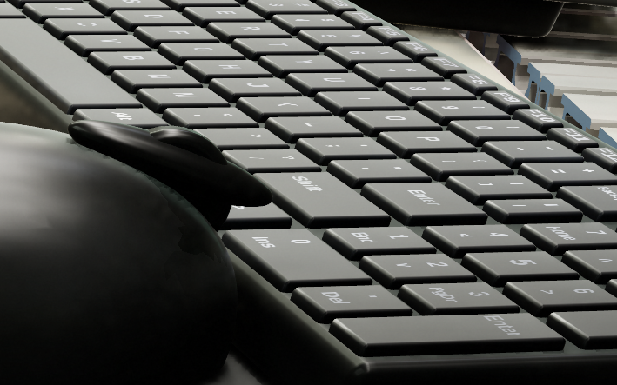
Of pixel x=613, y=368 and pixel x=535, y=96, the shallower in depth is pixel x=613, y=368.
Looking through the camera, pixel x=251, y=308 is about 0.58 m away.
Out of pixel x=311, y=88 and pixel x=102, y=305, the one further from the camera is pixel x=311, y=88.
